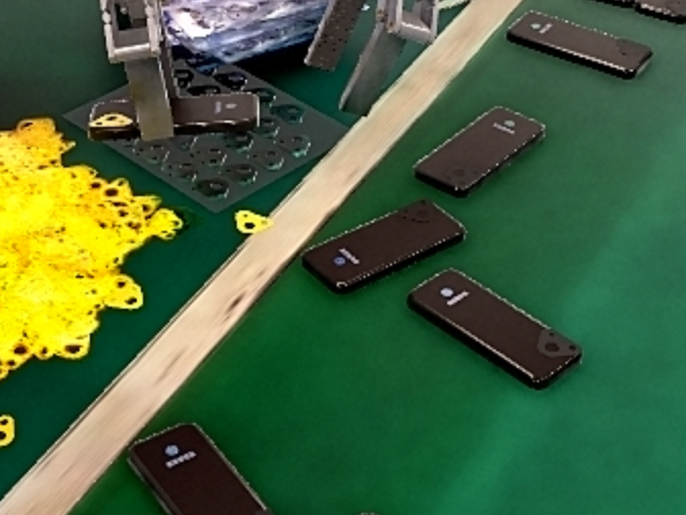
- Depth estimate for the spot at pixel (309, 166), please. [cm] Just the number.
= 116.6
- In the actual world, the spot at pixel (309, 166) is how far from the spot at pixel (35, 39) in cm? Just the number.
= 28.5
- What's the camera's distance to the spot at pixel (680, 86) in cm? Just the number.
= 127.7
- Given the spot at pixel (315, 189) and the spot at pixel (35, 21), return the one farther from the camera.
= spot at pixel (35, 21)
